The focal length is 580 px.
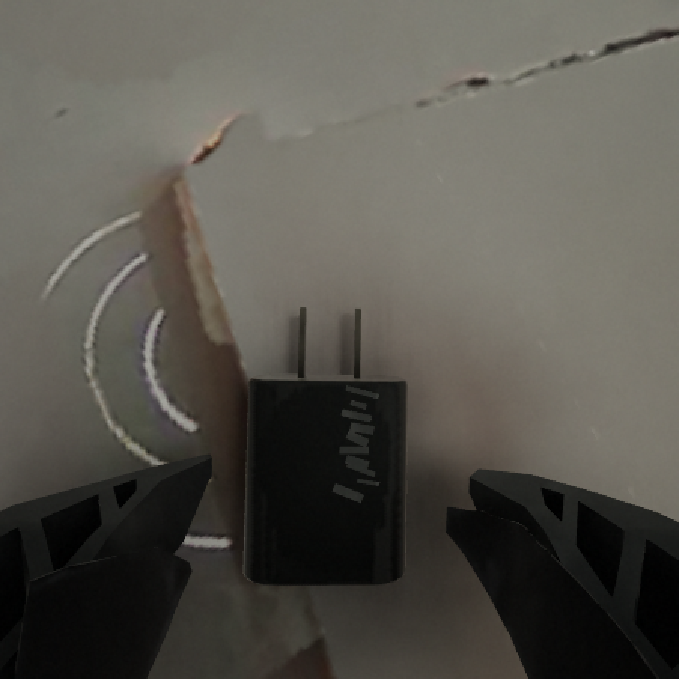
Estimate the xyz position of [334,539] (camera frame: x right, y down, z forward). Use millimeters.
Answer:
(-1, 42, 126)

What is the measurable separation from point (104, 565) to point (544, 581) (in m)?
0.054

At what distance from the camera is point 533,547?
0.079 m

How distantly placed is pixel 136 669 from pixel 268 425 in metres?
0.051

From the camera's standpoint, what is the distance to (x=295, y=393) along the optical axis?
12.5 centimetres

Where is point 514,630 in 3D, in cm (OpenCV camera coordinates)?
(2.6, 4.4, 8.9)

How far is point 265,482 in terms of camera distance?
0.126 metres

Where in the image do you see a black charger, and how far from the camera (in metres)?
[344, 471], 0.125 metres

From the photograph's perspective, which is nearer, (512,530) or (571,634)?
(571,634)

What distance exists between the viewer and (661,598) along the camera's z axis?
0.254ft

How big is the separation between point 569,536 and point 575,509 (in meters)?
0.011

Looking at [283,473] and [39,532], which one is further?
[283,473]

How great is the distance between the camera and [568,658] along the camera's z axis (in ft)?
0.227

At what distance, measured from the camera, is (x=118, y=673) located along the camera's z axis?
0.257ft

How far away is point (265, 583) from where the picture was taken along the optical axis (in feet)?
0.413

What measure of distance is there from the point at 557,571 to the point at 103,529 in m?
0.058

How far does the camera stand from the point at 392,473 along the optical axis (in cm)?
12.6

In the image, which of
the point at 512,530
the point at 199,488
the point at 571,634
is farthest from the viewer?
the point at 199,488
